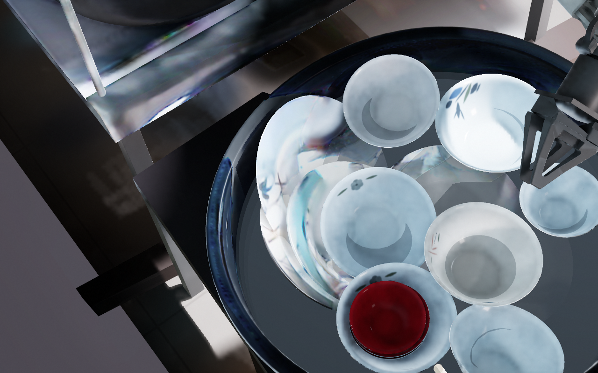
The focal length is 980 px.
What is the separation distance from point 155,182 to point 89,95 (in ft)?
0.546

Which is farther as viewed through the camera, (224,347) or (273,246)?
(224,347)

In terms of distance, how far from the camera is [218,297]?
140.6 centimetres

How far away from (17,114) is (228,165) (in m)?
1.317

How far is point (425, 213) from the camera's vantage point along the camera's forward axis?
1.270 metres

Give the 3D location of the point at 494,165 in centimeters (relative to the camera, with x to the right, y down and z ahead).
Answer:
(26.9, -2.9, 134.7)

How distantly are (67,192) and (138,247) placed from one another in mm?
238

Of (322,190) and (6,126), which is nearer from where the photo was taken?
(322,190)

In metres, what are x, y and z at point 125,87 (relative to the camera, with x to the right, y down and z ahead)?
(-0.252, -0.144, 1.418)

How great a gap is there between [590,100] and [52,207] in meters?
1.525

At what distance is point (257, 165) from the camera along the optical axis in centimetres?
125.9

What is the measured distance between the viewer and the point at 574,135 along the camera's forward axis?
1079mm

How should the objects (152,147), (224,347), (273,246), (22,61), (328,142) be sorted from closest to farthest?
(273,246), (328,142), (224,347), (152,147), (22,61)

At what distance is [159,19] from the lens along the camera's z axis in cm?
149.6

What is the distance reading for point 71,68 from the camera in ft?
4.888

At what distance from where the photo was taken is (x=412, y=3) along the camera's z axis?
2515 mm

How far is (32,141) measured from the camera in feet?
7.861
